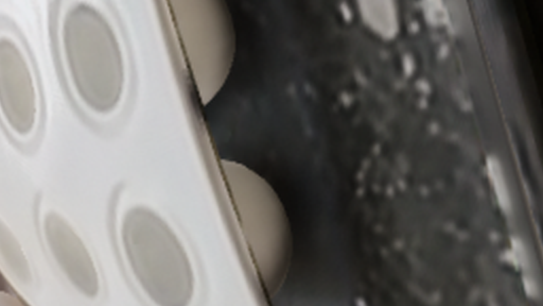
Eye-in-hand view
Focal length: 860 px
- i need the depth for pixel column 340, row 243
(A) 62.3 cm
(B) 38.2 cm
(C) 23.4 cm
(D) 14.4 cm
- (C) 23.4 cm
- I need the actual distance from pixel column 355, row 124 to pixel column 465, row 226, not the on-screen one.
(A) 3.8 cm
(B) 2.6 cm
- (A) 3.8 cm
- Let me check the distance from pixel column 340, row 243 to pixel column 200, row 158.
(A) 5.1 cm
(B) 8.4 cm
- (A) 5.1 cm
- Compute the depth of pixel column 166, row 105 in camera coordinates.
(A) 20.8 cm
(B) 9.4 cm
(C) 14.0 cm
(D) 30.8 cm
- (A) 20.8 cm
